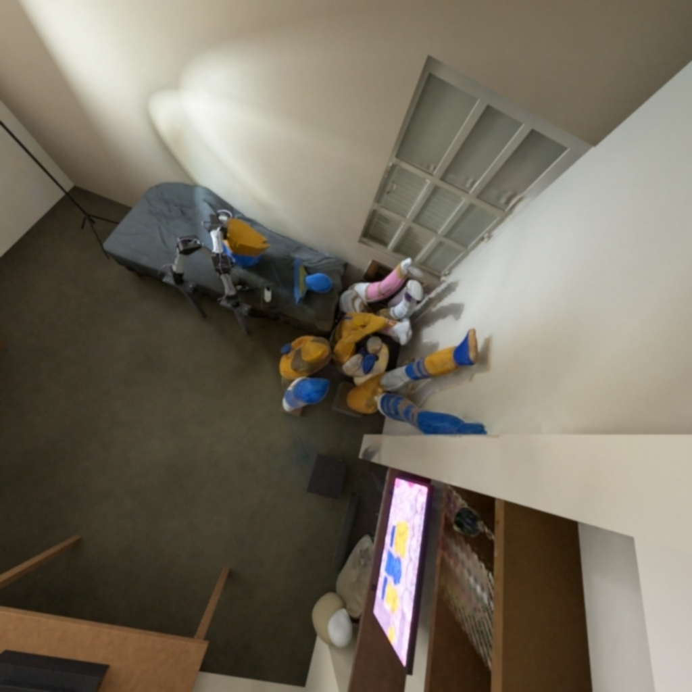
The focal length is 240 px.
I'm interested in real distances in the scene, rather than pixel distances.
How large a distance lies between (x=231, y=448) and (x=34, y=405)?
4.887 ft

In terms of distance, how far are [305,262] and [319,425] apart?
60.72 inches

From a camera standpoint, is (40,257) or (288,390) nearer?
(288,390)

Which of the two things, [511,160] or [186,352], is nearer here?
[511,160]

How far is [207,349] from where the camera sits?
2287 mm

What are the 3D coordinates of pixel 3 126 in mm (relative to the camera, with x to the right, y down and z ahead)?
(-2089, -1339, 1478)

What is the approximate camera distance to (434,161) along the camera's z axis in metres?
1.438

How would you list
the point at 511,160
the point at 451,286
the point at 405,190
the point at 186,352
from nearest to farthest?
the point at 511,160
the point at 405,190
the point at 451,286
the point at 186,352

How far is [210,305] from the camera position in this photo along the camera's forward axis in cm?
241.9

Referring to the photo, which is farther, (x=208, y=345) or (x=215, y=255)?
(x=208, y=345)

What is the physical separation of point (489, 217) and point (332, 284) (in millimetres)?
1295

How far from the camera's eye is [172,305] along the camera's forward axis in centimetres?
233.2

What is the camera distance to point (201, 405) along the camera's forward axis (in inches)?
84.00

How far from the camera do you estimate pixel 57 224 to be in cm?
230.1

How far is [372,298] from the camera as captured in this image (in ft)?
7.549

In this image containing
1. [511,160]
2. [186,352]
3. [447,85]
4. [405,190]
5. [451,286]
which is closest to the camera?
[447,85]

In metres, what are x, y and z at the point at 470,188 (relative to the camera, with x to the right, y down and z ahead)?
(0.779, -0.991, 1.520)

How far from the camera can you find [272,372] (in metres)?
2.368

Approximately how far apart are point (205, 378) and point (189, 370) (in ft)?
0.496

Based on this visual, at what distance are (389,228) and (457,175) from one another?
23.11 inches

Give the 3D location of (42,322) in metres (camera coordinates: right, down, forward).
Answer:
(-2.552, -0.196, 2.038)

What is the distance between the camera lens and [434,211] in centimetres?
171.7

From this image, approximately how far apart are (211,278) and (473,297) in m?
2.064
